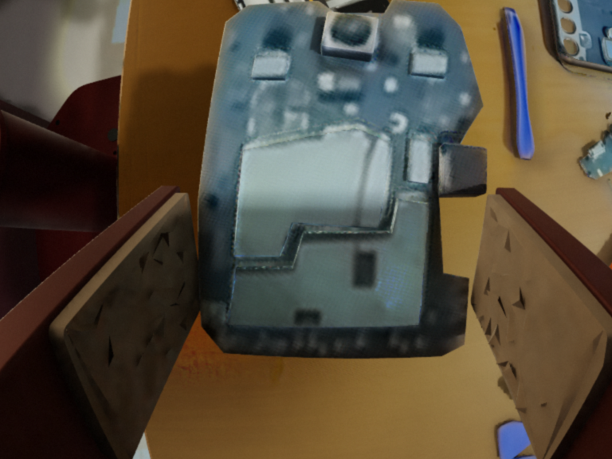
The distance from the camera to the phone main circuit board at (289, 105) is 7.4 centimeters.
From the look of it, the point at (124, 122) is 20.7 centimeters from the camera.
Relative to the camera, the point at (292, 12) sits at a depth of 7.5 centimeters.
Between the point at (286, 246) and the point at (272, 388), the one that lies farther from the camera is the point at (272, 388).
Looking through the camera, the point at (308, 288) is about 7.1 centimeters away.
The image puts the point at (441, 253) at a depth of 7.2 centimeters.
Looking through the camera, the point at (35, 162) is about 38.7 centimeters away.
